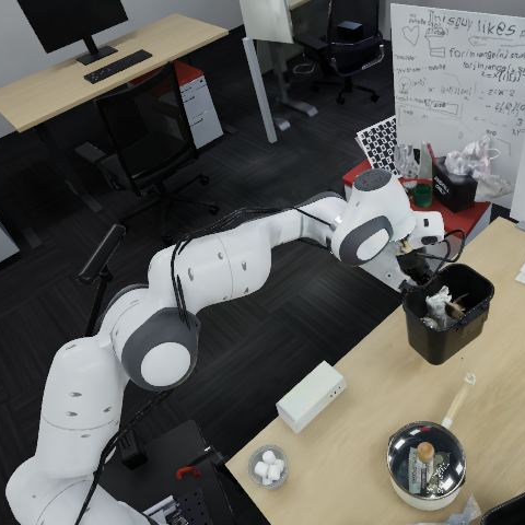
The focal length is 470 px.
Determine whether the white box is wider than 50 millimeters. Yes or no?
yes
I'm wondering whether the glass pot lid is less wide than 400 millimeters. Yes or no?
yes
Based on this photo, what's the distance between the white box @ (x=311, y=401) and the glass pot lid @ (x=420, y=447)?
~304 millimeters
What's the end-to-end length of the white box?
~181 millimeters
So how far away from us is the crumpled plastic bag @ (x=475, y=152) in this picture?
~1780 millimeters
